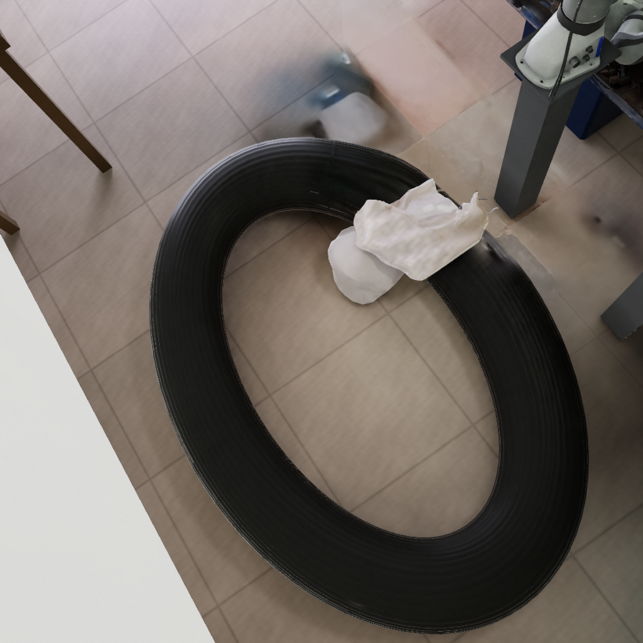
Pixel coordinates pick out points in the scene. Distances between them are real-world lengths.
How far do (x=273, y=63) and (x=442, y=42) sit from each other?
30.10 inches

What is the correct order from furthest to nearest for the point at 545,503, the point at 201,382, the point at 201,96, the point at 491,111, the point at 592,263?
the point at 201,96, the point at 491,111, the point at 592,263, the point at 201,382, the point at 545,503

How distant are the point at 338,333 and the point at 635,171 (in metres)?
1.327

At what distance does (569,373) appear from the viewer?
2.042 meters

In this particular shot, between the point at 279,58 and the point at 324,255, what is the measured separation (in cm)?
101.1

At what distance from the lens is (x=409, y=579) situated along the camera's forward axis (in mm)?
1901

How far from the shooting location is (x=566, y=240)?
2.358 metres

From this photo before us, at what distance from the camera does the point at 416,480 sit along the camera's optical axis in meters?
2.194

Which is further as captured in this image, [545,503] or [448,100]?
[448,100]

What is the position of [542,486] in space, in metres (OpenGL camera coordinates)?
(0.697, -0.519, -1.925)

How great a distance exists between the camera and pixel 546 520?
1.898 meters

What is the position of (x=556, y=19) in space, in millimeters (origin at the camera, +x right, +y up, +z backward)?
(589, 757, -1533)

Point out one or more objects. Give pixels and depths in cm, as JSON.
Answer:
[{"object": "white sack", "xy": [370, 244], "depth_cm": 222.3}, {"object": "black cable coil", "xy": [417, 581], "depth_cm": 189.7}]

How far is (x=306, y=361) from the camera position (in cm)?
238.3

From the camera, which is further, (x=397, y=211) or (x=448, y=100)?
(x=448, y=100)

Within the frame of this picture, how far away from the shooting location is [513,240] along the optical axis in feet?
7.844

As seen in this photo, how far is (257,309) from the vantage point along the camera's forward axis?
8.127ft

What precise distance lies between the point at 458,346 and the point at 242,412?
0.841 m
